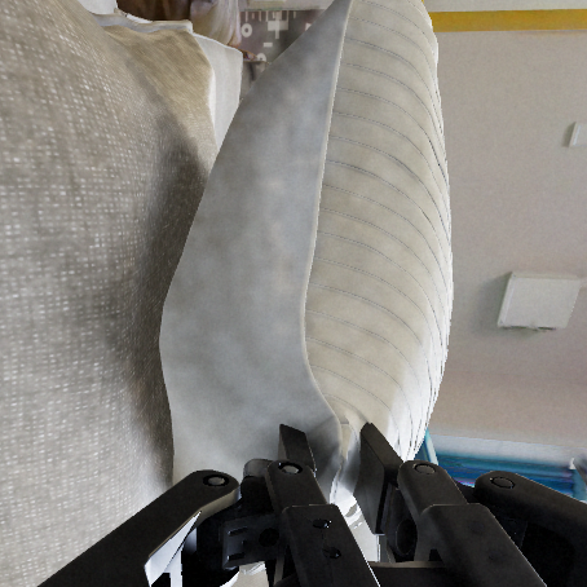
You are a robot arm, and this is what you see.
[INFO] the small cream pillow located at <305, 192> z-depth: 21.7 cm.
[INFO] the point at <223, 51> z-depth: 135.3 cm.
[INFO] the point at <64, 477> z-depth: 21.1 cm.
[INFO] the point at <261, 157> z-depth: 23.0 cm.
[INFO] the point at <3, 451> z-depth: 18.9 cm.
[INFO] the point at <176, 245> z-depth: 33.0 cm.
